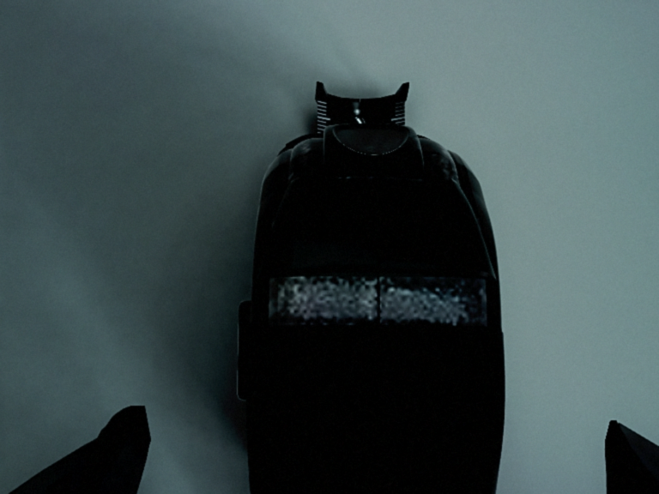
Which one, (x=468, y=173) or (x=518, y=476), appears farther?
(x=518, y=476)

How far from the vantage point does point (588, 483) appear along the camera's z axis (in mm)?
196

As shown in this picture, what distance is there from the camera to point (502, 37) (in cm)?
21.0

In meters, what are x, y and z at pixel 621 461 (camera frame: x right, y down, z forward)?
(0.047, 0.035, 0.123)

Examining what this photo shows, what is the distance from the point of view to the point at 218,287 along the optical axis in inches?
7.93

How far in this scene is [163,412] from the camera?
198mm

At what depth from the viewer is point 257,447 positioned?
119 mm

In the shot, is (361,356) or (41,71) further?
(41,71)

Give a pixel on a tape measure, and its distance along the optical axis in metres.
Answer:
(357,225), 0.122 metres

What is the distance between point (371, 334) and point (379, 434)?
0.050 ft

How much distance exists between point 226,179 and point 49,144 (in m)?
0.049

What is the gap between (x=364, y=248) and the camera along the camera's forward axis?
12.0 centimetres

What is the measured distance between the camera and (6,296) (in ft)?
0.659

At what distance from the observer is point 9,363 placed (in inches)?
7.83

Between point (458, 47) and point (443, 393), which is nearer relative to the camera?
point (443, 393)

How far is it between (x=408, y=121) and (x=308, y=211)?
91 mm

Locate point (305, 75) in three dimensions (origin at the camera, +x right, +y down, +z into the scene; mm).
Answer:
(-6, -47, 208)

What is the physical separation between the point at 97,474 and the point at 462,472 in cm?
5.5
